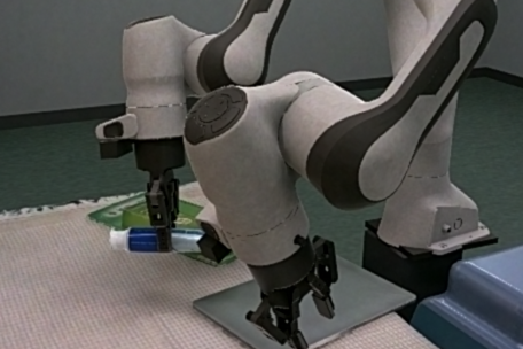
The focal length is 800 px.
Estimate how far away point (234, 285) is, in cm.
135.7
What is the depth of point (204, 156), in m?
0.749
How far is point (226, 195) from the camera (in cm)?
77.3
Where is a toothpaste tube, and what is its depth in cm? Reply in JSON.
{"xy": [138, 238], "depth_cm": 120.9}
